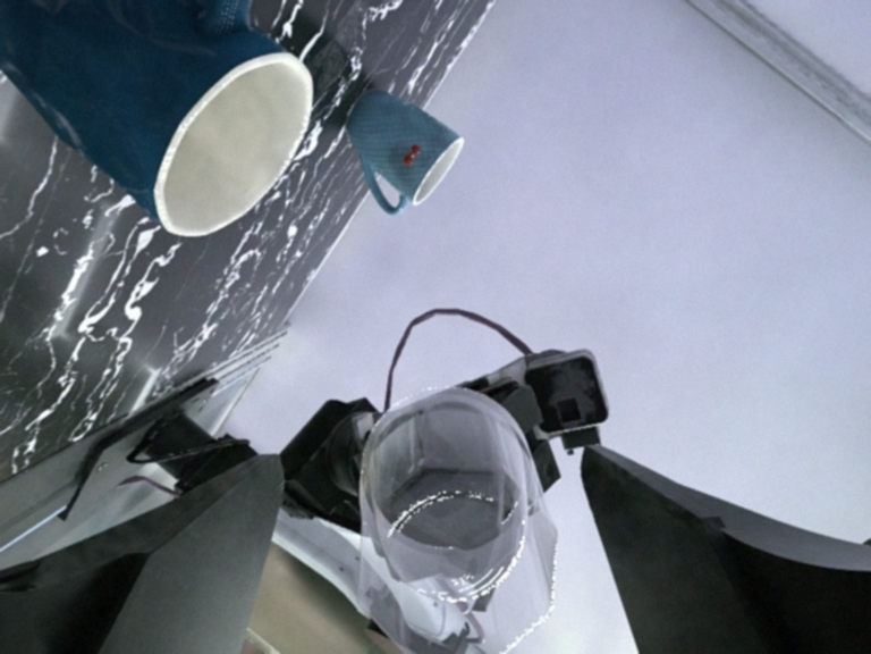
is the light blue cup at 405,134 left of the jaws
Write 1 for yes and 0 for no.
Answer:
1
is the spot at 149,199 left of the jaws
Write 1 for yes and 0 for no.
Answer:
1
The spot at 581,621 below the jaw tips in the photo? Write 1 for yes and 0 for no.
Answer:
1.
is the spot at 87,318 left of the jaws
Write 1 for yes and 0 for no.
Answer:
1
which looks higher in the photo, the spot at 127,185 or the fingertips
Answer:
The spot at 127,185 is higher in the photo.
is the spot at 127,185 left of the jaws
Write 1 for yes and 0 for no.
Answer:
1
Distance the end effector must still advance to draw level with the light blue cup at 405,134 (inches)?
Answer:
16.6in forward.
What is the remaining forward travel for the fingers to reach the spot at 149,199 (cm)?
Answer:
About 8.9cm along the axis.
